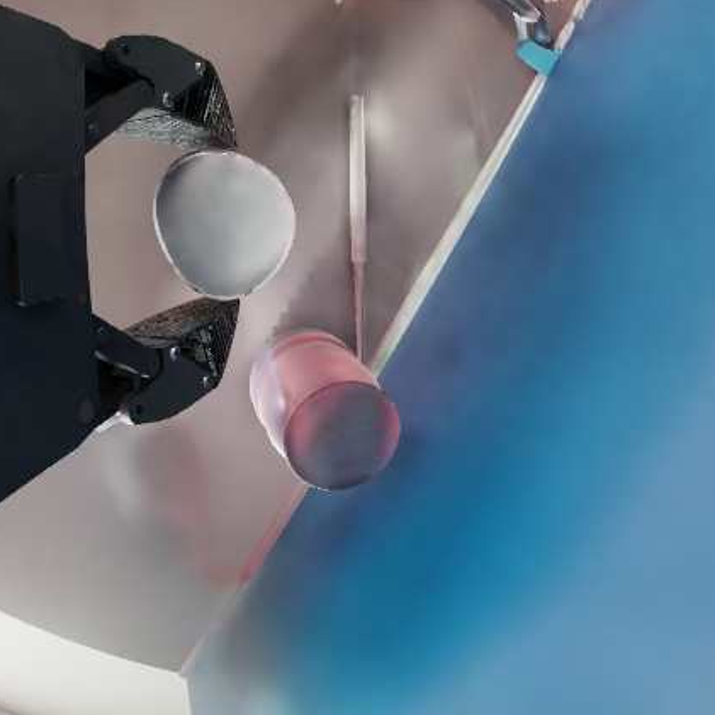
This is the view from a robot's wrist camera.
Relative to where the jaws point in the wrist view, the turquoise paper scrap at [535, 56] is 141 mm up.
Taken left-right from the claw, the thin white cylinder at [355, 196] is located 42 mm right.
Ignoring sideways offset, the dark grey marker at [530, 17] is ahead of the fingertips along the tool axis by 149 mm.
The lateral and vertical move bringing the gripper in line with the dark grey marker at [530, 17] is 170 mm right and 169 mm up.
To be level with the thin white cylinder at [355, 196], the gripper must still advance 88 mm.
In this image, the depth of the turquoise paper scrap at [535, 56] is roughly 304 mm.
